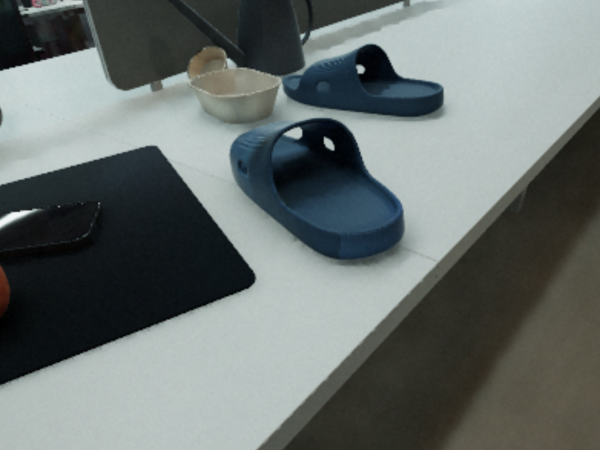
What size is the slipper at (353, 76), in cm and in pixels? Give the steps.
Real size ≈ 20.4 cm
Edges: (305, 71), (443, 87)
Apparent size = √((443 - 305)² + (87 - 71)²) = 139 px
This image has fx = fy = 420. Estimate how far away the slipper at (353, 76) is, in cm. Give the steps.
Distance from the camera = focal length · real size / apparent size = 420 · 20.4 / 139 = 61.6 cm
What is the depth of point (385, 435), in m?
1.000
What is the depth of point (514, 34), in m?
0.924
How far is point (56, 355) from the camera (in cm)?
30.0
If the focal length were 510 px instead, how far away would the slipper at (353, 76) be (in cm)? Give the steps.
Distance from the camera = focal length · real size / apparent size = 510 · 20.4 / 139 = 74.8 cm
